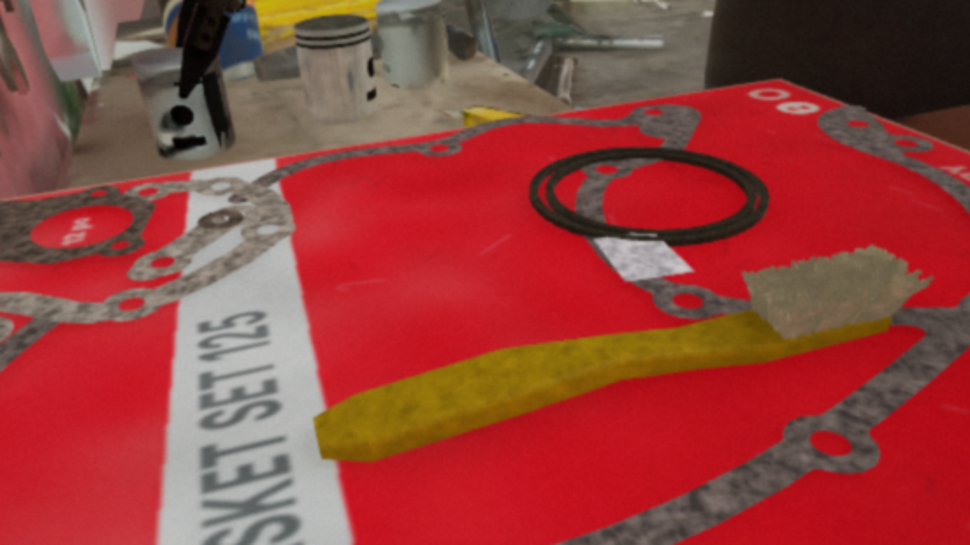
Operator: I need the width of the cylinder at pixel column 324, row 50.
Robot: 2.2 in
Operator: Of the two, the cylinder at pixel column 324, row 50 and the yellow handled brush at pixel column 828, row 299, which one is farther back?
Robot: the cylinder
